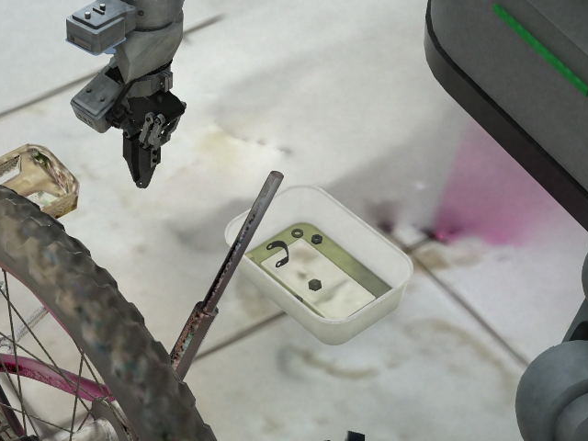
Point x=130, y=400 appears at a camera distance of 1.22 m.
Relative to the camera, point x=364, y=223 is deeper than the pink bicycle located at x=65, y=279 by 0.80 m.
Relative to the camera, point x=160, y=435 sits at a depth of 1.22 m.
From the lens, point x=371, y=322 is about 2.00 m away.
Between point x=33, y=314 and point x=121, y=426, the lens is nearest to point x=121, y=426.
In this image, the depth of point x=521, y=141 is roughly 2.08 m.
